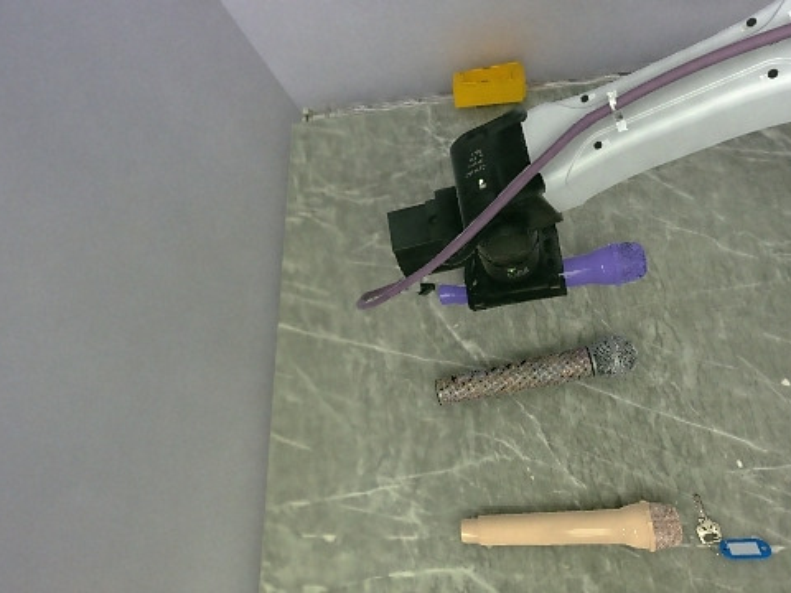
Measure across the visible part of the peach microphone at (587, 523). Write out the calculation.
Actual size ≈ 23.3 cm
Edges: (461, 519), (681, 527)
Apparent size = √((681 − 461)² + (527 − 519)²) = 220 px
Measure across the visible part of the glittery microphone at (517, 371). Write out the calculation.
Actual size ≈ 23.7 cm
Edges: (435, 385), (637, 353)
Apparent size = √((637 − 435)² + (385 − 353)²) = 205 px
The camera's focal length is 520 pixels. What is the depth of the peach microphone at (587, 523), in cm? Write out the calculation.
Depth = focal length × actual size ÷ apparent size = 520 × 23.3 ÷ 220 = 55.1 cm
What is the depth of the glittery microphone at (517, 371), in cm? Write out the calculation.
Depth = focal length × actual size ÷ apparent size = 520 × 23.7 ÷ 205 = 60.1 cm
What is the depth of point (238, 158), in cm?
66.5
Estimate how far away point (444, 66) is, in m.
0.77
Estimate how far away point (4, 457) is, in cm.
35.5
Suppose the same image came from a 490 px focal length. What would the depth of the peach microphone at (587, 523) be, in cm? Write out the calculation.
Depth = focal length × actual size ÷ apparent size = 490 × 23.3 ÷ 220 = 51.9 cm
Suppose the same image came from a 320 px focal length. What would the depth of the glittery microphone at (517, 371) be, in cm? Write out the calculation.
Depth = focal length × actual size ÷ apparent size = 320 × 23.7 ÷ 205 = 37.0 cm
